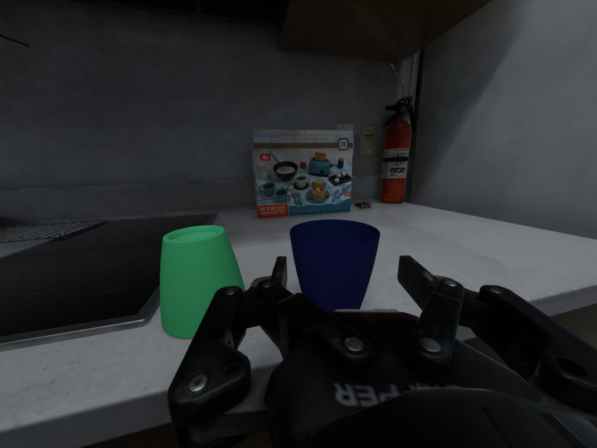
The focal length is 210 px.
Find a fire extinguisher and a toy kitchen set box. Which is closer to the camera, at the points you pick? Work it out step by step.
Fire extinguisher: at (392, 149), depth ≈ 71.9 cm
Toy kitchen set box: at (290, 165), depth ≈ 56.9 cm
Depths: 56.9 < 71.9
Answer: toy kitchen set box
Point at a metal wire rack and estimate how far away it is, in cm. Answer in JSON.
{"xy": [73, 223], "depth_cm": 55.3}
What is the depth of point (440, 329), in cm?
7.5
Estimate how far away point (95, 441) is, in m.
0.13
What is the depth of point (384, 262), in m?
0.30
